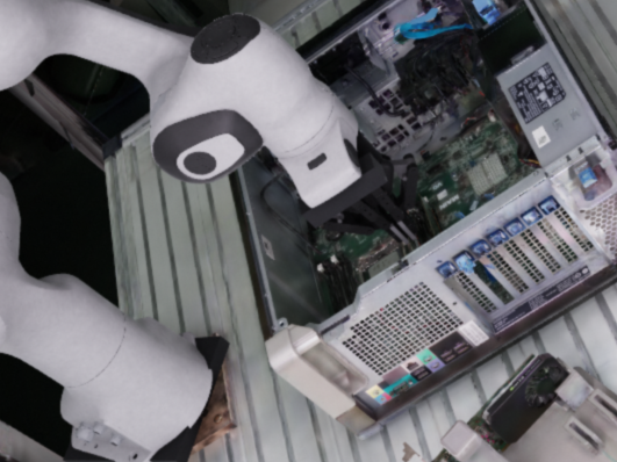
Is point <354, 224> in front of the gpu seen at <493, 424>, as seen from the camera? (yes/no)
no

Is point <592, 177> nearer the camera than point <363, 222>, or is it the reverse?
point <592, 177>

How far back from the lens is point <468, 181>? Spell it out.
one hundred fifty-one centimetres

